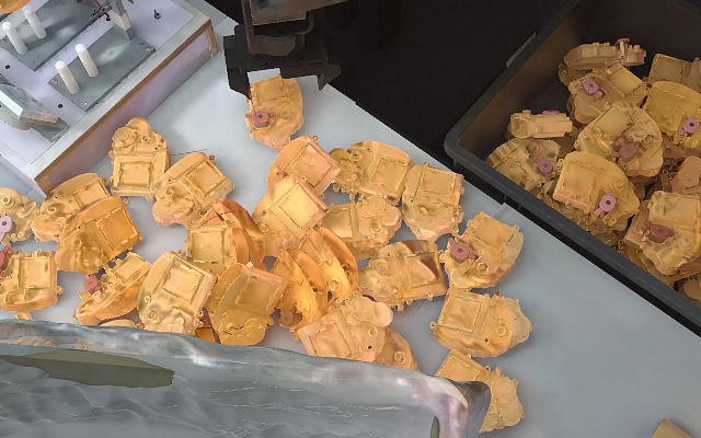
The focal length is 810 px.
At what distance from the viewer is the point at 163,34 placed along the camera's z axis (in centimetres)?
105.3

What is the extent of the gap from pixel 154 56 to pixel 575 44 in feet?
2.074

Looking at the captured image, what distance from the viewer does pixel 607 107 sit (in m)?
1.057

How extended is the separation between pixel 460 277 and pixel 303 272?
18.3cm

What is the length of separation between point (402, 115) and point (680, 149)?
0.669 meters

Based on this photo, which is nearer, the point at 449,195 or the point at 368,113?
the point at 449,195

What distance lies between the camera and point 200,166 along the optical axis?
40.19 inches

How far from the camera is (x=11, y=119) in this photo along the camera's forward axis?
939 millimetres

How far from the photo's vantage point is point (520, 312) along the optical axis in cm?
91.5

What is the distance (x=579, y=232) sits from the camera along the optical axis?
968 millimetres

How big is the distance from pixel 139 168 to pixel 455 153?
39.9 cm

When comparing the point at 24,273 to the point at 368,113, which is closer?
the point at 24,273

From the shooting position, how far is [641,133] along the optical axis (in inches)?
40.41

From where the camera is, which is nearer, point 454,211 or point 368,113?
point 454,211

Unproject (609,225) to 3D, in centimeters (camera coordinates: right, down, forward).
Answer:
(31.6, 0.7, 98.7)

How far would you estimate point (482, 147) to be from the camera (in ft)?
3.768

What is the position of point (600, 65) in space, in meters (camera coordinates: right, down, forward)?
(0.373, -0.229, 1.204)
